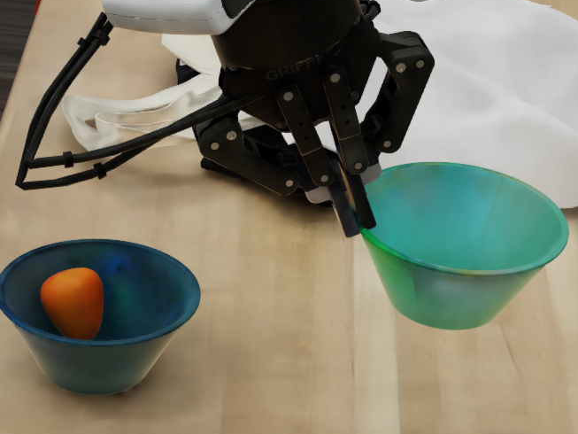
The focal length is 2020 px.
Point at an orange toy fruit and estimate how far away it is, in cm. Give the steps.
Pixel: (85, 296)
Edges: (42, 303), (103, 303)
Span in the image = 103 - 42 = 61 px
Actual span ~ 3.6 cm
Depth = focal length * actual span / span in the image = 2020 * 3.6 / 61 = 119.2 cm
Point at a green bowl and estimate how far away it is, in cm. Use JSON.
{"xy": [485, 228], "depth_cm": 114.6}
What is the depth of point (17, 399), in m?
1.187
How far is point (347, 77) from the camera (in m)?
1.020
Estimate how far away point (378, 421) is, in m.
1.198
